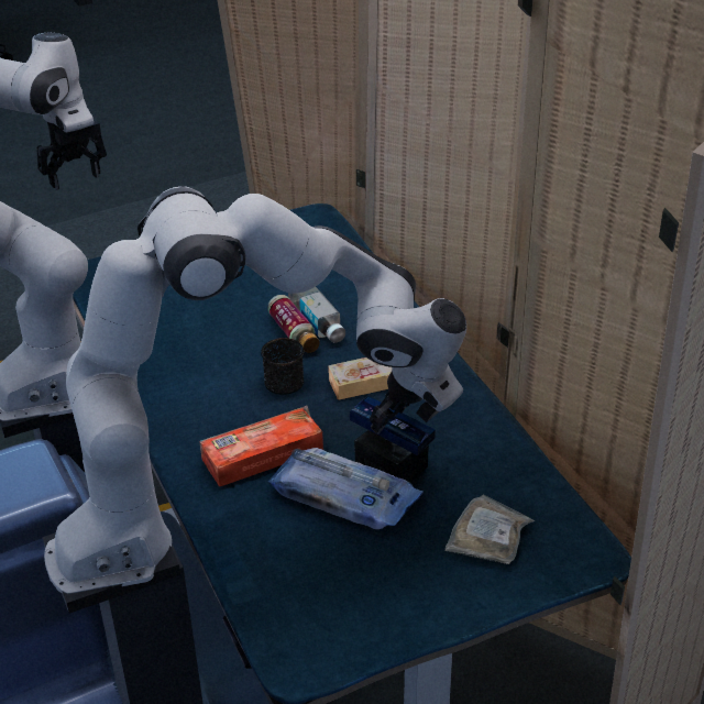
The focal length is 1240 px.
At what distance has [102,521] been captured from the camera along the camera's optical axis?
2122 millimetres

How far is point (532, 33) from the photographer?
2.142 meters

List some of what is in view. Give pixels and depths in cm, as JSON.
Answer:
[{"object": "orange box", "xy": [251, 455], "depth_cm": 237.0}, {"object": "dark blue long box", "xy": [397, 432], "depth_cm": 229.2}, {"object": "clear test tube", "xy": [333, 465], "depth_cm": 230.7}, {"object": "black mesh pen holder", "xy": [283, 376], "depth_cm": 255.9}, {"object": "light blue wipes pack", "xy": [365, 512], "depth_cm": 225.5}]

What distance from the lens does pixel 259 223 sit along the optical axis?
1.864 m

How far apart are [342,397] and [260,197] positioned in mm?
771

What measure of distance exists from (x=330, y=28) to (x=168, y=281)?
1.352 m

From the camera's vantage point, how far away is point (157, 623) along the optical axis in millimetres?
2276

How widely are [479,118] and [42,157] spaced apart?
96.3 centimetres

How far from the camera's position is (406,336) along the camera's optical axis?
2.062m

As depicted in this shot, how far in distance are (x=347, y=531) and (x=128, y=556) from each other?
400mm

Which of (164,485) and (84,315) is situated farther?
(84,315)

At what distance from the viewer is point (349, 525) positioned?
229.4 centimetres

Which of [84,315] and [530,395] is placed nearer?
[530,395]

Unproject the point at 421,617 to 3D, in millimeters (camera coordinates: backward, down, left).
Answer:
(-2121, 453, -119)

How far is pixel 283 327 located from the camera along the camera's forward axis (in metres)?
2.721

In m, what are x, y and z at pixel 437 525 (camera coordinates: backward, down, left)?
(-2.291, 0.319, -0.157)

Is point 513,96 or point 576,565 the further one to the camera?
point 513,96

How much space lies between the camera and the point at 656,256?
7.401ft
